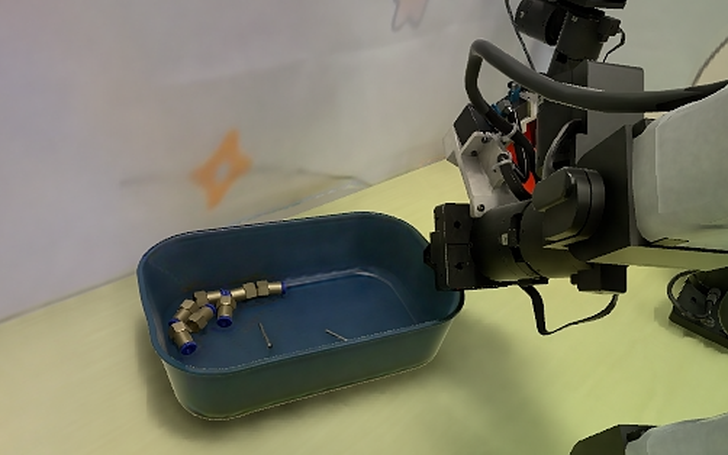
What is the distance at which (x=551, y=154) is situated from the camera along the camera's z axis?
0.984 ft

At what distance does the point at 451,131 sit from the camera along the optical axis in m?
0.445

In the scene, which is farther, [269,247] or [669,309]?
[669,309]

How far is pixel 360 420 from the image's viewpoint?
408 millimetres

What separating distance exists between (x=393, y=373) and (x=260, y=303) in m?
0.148

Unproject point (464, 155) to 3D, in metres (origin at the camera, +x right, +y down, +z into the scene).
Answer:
(0.081, -0.057, 0.428)

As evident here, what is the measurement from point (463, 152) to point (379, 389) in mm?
204

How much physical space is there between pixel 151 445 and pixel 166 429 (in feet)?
0.048

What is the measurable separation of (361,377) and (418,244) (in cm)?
15.0

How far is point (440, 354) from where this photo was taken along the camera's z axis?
478mm

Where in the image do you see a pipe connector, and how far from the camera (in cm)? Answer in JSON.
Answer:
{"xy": [182, 331], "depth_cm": 44.9}

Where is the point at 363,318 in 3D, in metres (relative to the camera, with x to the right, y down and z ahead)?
(0.000, 0.086, 0.505)

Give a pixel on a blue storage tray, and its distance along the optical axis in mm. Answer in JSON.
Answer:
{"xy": [396, 313], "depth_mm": 515}

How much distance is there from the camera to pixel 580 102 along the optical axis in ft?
0.836

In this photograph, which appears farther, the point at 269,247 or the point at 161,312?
the point at 269,247

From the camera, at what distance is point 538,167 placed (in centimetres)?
34.5

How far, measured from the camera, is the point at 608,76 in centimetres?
31.1

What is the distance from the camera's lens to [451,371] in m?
0.461
